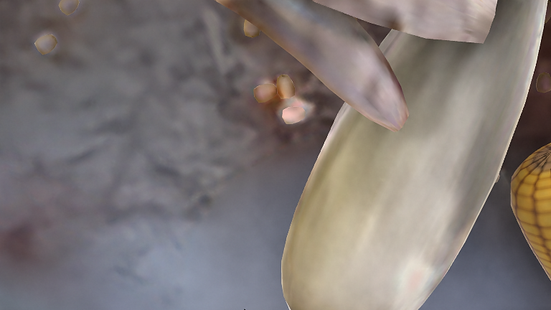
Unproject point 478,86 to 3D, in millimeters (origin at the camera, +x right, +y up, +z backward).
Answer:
(62, 21, -179)

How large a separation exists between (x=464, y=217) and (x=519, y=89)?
1.80 inches

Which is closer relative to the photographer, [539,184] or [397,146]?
[397,146]

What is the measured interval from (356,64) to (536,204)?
0.106m

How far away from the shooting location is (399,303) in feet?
0.675

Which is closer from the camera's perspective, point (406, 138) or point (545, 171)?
point (406, 138)

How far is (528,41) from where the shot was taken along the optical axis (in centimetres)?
18.5

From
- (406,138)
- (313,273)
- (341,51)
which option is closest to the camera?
(341,51)

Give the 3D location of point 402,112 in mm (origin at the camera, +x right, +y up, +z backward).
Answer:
(32, 11, -149)

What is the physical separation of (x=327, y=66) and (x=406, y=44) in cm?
5.2

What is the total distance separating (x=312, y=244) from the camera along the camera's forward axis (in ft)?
0.674

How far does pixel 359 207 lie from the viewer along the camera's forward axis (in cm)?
19.3

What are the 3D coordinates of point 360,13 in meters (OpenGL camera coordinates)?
(0.020, 0.034, -0.140)

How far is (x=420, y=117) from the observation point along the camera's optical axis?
0.596 feet

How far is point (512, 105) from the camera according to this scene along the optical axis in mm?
190

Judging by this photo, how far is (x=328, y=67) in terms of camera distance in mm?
145

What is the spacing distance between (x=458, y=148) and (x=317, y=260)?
0.061m

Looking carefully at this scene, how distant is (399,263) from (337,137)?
1.86 inches

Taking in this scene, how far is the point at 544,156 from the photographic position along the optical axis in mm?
219

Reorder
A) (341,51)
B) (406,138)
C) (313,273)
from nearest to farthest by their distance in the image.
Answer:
(341,51)
(406,138)
(313,273)

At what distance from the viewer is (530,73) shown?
193mm

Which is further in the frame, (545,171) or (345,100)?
(545,171)

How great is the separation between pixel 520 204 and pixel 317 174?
0.077 m
